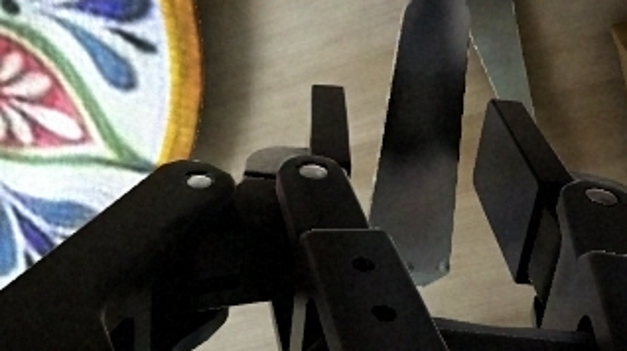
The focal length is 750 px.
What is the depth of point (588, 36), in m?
0.233
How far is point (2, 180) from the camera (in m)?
0.283
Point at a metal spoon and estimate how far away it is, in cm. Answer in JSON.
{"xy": [426, 158], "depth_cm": 17.7}
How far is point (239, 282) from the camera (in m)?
0.122
